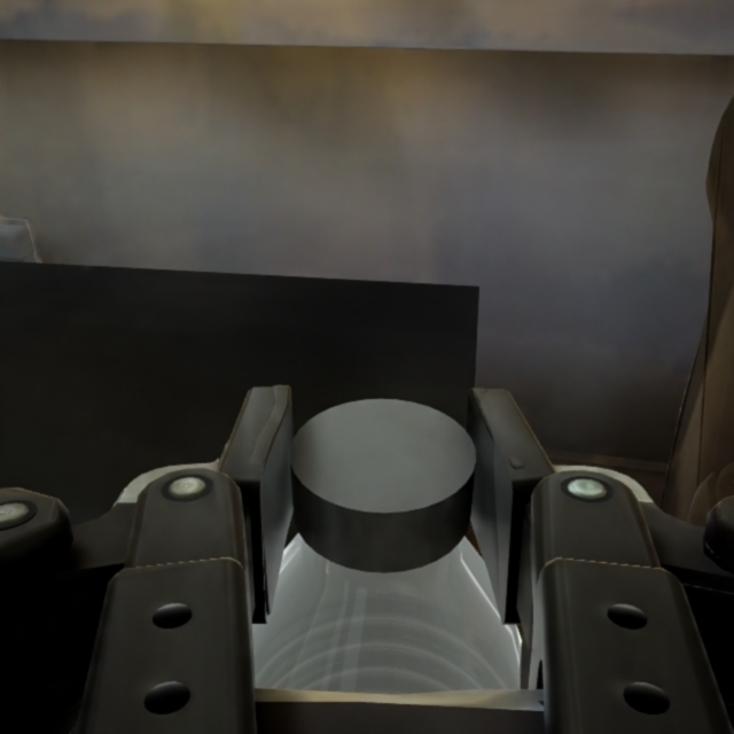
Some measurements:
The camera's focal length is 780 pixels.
The depth of the point at 510,33 is 0.691 m.
The depth of the point at 61,477 is 0.467 m.
The depth of the point at 614,396 is 0.916 m.
